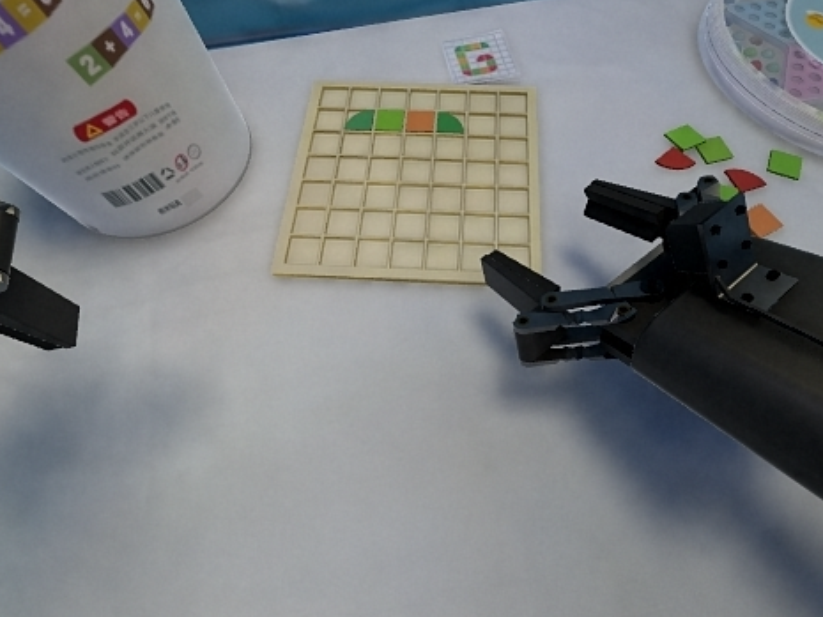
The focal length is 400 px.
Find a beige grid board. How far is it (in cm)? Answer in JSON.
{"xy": [353, 220], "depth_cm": 34.6}
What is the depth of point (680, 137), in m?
0.371
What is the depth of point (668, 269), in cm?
20.5
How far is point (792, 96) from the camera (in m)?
0.352
